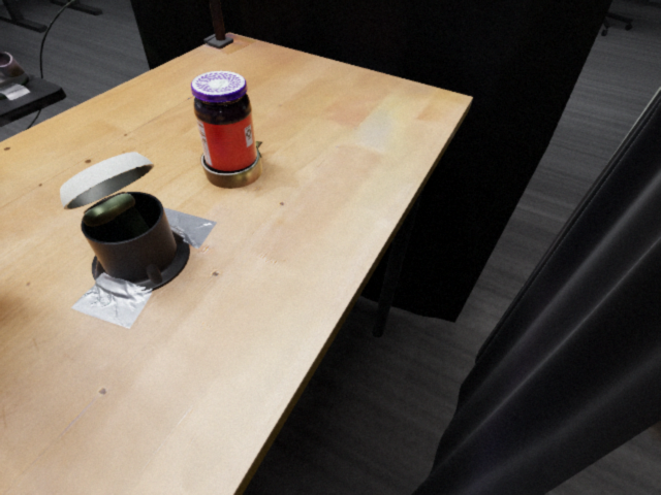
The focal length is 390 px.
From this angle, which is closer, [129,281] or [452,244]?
[129,281]

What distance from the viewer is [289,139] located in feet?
2.06

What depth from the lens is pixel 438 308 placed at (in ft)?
4.47

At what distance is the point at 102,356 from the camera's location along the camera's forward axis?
0.37 metres

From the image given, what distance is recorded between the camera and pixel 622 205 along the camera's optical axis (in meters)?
0.55

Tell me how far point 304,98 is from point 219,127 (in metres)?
0.29

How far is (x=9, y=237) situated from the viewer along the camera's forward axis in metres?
0.46

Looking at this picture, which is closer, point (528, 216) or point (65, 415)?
point (65, 415)

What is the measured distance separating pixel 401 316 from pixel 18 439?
122.2cm

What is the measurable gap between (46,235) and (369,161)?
43.8cm

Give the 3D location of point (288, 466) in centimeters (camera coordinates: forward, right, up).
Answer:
(107.5, -11.6, -60.9)

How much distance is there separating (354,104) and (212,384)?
0.55m

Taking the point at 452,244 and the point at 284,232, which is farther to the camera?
the point at 452,244

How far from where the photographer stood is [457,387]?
4.093 feet

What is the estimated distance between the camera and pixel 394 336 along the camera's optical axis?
1362 millimetres

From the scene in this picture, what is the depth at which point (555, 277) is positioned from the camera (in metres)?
0.72

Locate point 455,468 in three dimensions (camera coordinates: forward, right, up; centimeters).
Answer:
(63.5, 20.6, -36.4)
